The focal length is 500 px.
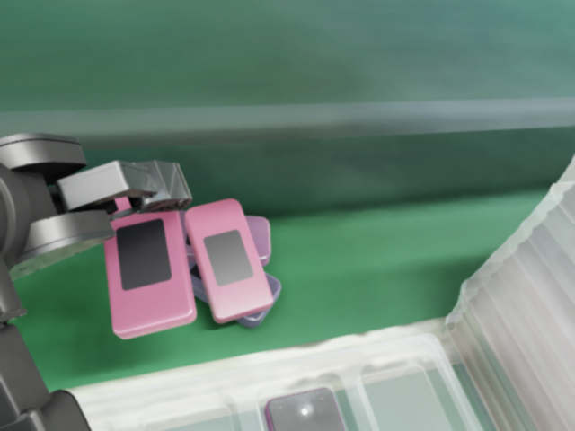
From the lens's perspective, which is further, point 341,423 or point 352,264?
point 352,264

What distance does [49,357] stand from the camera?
41.2 centimetres

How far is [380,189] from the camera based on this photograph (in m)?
0.616

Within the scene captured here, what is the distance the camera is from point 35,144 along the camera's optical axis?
8.70 inches

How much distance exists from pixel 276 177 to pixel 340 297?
17.3 cm

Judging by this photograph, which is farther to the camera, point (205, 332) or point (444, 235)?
point (444, 235)

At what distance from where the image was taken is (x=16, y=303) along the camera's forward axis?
195mm

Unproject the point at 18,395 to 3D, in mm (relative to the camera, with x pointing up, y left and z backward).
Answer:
(-65, 97, -182)

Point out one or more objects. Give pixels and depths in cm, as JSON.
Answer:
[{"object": "stacked tray", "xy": [564, 347], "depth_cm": 32.6}]

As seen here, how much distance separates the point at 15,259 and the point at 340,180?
1.458ft

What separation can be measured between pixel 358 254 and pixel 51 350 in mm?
308

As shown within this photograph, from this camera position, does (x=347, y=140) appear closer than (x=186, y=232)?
No

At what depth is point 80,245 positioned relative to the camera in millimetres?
235

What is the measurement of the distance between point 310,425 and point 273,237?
213 millimetres

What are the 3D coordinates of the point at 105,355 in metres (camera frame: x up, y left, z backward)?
(-0.117, 0.152, -0.421)

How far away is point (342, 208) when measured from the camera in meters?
0.583

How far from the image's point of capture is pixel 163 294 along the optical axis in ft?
1.103

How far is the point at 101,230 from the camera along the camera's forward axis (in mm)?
240
